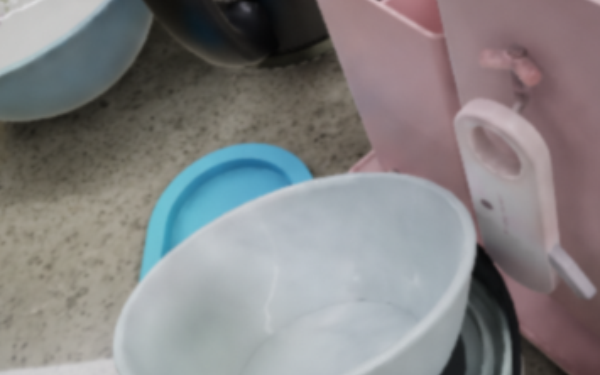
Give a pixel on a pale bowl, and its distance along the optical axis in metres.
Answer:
(316,308), 0.391 metres

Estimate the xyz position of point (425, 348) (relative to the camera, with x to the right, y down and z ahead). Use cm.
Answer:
(4.4, 5.6, 27.7)

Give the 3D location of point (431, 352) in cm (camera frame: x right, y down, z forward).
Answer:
(4.7, 5.9, 28.3)

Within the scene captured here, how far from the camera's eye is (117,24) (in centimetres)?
53.7

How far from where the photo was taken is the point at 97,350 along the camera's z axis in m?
0.48

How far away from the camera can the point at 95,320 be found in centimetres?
49.4

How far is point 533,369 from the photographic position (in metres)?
0.39

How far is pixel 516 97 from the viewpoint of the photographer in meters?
0.27

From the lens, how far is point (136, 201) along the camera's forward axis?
1.776ft

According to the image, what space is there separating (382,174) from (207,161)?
0.18m

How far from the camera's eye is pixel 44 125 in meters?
0.62

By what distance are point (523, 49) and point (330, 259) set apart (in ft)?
0.56

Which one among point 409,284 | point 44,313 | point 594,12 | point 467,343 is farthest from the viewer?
point 44,313

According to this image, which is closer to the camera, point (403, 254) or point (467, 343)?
point (467, 343)

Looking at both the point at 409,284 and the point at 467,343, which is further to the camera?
the point at 409,284

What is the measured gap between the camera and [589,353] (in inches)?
14.98

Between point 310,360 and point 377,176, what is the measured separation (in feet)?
0.29

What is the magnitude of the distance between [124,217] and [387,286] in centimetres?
22.6
